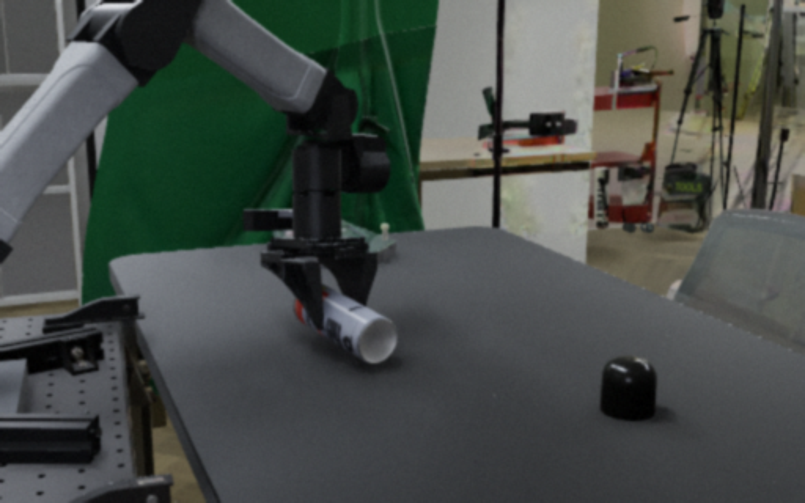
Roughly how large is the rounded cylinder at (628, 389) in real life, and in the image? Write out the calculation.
Physical size: about 6.2 cm
Opposite edges: (628, 355), (628, 420)
Size in pixels = 420 - 355 = 65 px
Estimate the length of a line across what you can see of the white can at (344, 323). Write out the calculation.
Physical size: about 5.1 cm
Opposite edges: (334, 342), (356, 302)
Size in pixels = sqrt((356 - 334)^2 + (342 - 302)^2) = 46 px
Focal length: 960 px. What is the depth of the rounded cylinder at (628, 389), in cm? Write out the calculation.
Distance = focal length * physical size / size in pixels = 960 * 6.2 / 65 = 91.6 cm
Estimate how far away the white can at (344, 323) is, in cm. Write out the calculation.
Distance = focal length * physical size / size in pixels = 960 * 5.1 / 46 = 106.4 cm
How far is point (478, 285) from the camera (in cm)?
137.8
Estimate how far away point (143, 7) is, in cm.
88.9
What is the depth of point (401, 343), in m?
1.129
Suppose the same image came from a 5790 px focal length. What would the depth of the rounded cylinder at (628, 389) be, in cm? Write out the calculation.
Distance = focal length * physical size / size in pixels = 5790 * 6.2 / 65 = 552.3 cm
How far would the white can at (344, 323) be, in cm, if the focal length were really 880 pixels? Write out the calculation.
Distance = focal length * physical size / size in pixels = 880 * 5.1 / 46 = 97.6 cm
